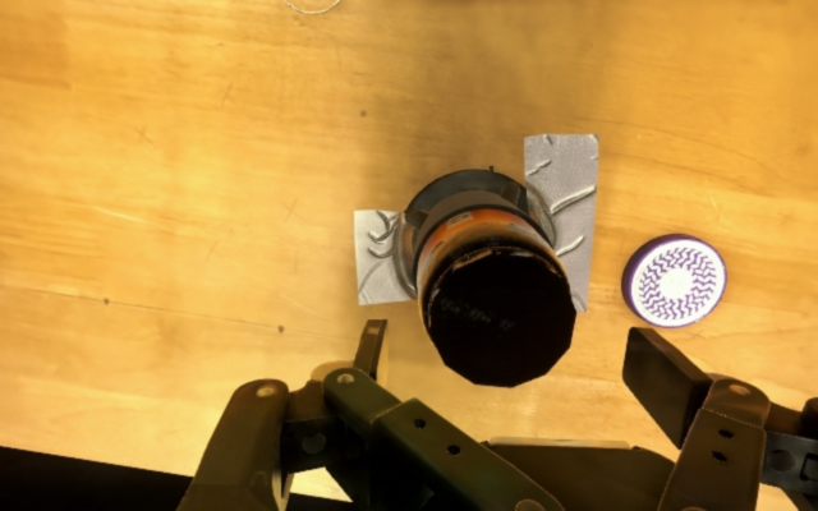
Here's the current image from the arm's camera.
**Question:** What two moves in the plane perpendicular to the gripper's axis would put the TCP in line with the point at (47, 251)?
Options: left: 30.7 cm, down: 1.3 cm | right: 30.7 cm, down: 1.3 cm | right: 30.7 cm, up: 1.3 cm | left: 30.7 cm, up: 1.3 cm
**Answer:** left: 30.7 cm, down: 1.3 cm

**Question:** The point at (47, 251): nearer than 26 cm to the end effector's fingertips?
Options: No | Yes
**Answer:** No

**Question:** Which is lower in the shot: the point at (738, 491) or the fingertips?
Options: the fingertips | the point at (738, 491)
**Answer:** the point at (738, 491)

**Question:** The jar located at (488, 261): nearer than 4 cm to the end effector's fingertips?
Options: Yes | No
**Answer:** Yes

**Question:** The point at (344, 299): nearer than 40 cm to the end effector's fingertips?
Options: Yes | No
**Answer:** Yes

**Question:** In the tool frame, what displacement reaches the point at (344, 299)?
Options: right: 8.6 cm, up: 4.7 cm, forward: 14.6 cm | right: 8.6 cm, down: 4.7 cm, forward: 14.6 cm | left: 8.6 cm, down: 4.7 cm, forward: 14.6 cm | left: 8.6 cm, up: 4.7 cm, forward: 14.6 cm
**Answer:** left: 8.6 cm, down: 4.7 cm, forward: 14.6 cm

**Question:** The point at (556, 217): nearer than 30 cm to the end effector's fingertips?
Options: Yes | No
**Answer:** Yes

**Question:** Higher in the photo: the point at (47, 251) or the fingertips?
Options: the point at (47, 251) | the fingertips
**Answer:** the point at (47, 251)

